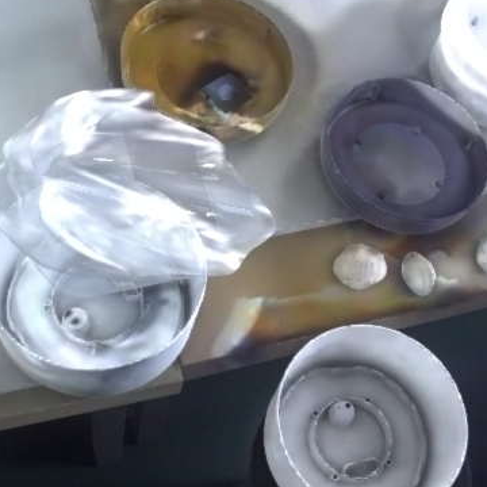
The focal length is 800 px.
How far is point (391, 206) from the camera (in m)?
0.805
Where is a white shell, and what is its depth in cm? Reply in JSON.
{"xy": [386, 402], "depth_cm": 79.2}
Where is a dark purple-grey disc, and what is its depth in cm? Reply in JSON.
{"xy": [402, 180], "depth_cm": 82.3}
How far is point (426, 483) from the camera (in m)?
0.753
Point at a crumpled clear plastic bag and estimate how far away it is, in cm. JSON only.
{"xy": [117, 184], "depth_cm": 59.2}
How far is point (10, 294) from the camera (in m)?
0.681
